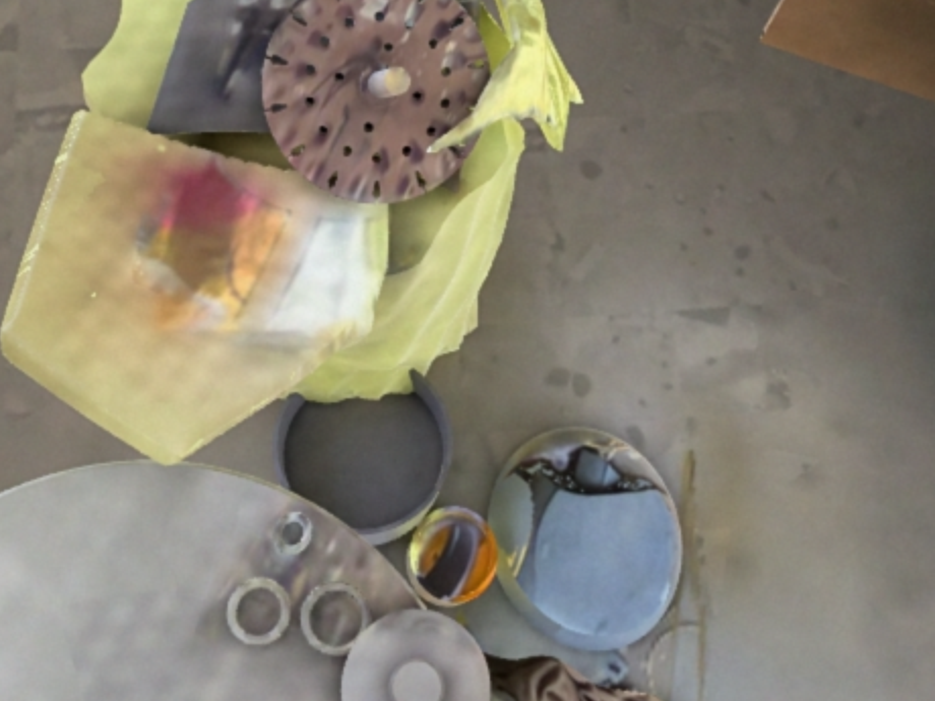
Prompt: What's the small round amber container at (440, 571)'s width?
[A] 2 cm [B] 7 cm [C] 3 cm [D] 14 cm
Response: [B] 7 cm

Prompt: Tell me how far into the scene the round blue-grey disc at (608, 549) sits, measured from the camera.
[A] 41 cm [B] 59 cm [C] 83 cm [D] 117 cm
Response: [D] 117 cm

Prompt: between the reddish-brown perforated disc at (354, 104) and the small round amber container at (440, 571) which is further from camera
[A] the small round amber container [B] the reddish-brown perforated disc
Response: [A] the small round amber container

